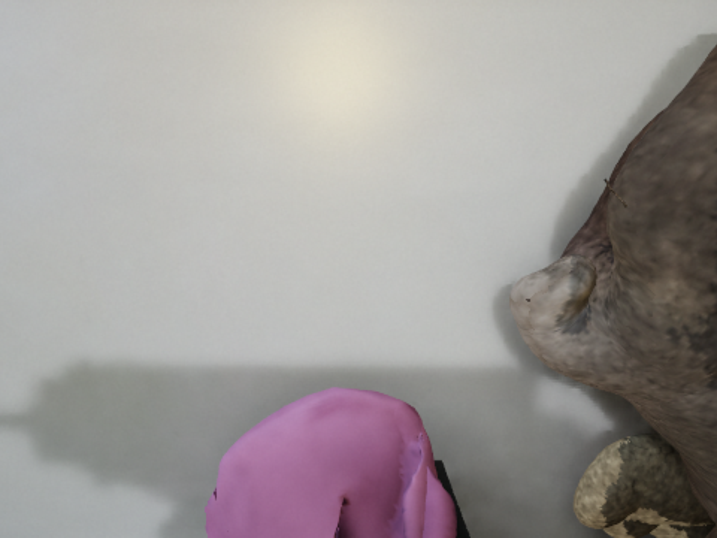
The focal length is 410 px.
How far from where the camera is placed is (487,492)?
0.155 metres

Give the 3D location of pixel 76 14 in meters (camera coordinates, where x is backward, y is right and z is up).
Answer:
(-0.125, -0.087, 0.079)

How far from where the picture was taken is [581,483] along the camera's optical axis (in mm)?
143

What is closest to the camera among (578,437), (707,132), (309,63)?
(707,132)

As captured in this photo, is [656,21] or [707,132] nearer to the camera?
[707,132]

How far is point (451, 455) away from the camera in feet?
0.499

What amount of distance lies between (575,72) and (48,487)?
0.234 m

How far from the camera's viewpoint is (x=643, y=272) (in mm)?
99

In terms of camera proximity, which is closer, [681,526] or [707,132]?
[707,132]

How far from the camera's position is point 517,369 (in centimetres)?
14.8

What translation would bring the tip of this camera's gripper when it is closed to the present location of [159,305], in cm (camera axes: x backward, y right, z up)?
(-1.6, -6.7, 5.3)

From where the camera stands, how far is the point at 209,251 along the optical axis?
5.41 inches

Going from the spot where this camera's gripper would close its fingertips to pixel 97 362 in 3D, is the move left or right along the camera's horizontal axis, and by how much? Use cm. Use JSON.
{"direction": "left", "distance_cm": 9.0}

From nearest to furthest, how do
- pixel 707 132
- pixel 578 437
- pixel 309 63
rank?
pixel 707 132 < pixel 309 63 < pixel 578 437

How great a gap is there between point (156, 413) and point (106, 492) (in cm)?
3.7

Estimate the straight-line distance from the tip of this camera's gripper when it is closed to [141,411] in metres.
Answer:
0.081

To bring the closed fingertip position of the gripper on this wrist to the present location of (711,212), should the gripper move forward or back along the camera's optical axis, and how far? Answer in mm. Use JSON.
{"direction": "back", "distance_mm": 35}

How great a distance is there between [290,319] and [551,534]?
0.131 m

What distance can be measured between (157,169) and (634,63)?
0.158 metres

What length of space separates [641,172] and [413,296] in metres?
0.073

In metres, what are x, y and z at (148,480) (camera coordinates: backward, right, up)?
(-0.150, -0.078, -0.078)

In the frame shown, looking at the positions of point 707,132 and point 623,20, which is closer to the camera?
point 707,132

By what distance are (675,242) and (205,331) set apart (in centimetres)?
13.6

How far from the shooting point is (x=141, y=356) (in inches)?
5.60

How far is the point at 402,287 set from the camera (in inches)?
5.58

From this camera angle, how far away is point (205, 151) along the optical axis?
5.21 inches

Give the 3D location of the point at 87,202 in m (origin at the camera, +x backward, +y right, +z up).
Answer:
(-0.134, -0.090, 0.022)
